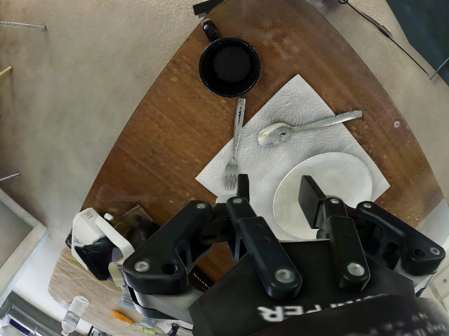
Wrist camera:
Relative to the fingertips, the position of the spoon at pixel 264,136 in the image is higher.
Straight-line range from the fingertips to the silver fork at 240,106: 11 inches.
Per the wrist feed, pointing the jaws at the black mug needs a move up.
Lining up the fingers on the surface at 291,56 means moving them 3 inches right and 5 inches up.
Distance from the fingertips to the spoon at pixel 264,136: 10 inches.
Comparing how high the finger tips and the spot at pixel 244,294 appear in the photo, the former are higher.
